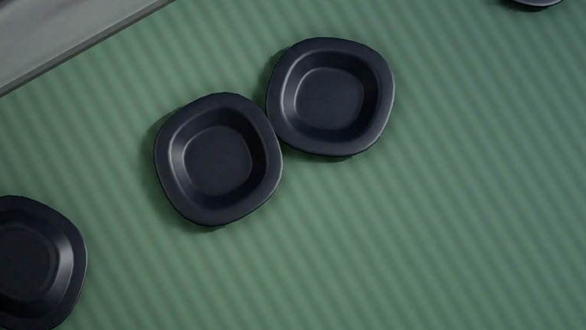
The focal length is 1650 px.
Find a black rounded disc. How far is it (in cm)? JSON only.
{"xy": [194, 169], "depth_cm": 80.8}
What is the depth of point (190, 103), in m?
0.81
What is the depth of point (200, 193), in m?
0.81
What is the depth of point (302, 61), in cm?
82.3
